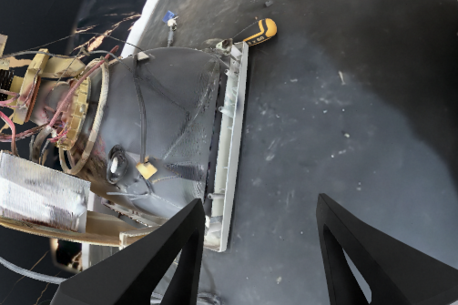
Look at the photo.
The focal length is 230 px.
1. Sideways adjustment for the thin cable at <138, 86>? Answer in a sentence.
To line the gripper up with the thin cable at <138, 86>, it needs to move 4.5 in left.
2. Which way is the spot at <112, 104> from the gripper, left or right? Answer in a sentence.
Relative to the end effector, the spot at <112, 104> falls on the left.
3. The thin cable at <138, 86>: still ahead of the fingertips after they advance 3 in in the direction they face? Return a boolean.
True
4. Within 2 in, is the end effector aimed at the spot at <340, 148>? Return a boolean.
False
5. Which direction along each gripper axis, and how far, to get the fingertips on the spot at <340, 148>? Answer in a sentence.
In the gripper frame, the offset from the fingertips to the spot at <340, 148> is 3.6 in right, 1.8 in down and 5.3 in forward.
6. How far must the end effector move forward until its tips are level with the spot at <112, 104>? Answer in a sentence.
In the gripper's forward direction, the gap from the tips to the spot at <112, 104> measures 5.4 in.
